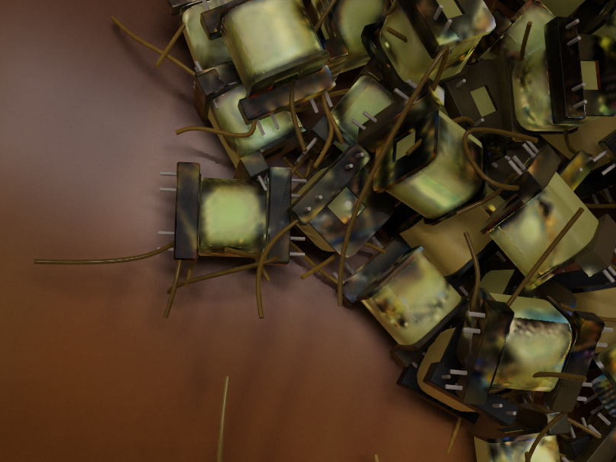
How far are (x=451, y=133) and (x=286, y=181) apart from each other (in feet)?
0.097

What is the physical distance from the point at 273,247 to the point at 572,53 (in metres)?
0.059

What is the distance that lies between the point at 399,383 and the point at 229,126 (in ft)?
0.191

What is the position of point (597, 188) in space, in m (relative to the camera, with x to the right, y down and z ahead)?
(0.054, -0.008, 0.145)

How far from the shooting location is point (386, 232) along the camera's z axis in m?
0.149

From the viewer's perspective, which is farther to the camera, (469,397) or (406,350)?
(406,350)

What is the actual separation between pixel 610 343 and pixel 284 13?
8.3 centimetres

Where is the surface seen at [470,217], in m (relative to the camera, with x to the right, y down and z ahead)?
(0.030, -0.003, 0.141)

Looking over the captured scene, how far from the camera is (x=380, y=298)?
138 millimetres

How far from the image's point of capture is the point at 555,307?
0.130m

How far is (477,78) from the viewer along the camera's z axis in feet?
0.475

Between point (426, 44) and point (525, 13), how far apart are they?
3.5cm

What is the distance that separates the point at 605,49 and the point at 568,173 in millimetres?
22

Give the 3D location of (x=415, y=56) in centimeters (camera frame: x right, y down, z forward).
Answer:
(1.8, -2.9, 13.0)

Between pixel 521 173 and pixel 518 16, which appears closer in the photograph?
pixel 521 173

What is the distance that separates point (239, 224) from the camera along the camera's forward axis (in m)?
0.135

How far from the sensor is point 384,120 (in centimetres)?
13.2

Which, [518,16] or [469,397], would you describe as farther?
[518,16]

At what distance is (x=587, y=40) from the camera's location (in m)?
0.133

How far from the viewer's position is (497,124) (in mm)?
144

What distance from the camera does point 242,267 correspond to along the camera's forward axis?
0.133 meters
